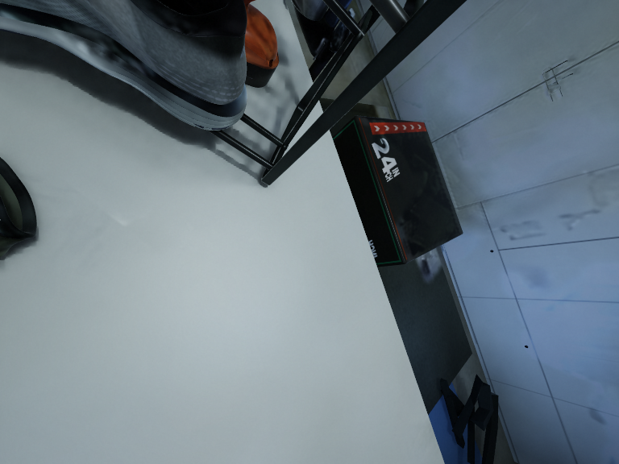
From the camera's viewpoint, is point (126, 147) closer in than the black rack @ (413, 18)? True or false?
false
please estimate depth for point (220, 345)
I'd say 0.264 m.
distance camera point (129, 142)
Somewhere near 0.257 m.
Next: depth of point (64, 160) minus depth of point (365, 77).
0.064 m farther.
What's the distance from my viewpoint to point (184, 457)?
0.227 m or so.
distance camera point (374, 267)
I'd estimate 0.424 m.
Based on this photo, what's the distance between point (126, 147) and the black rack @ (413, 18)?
About 0.294 m.
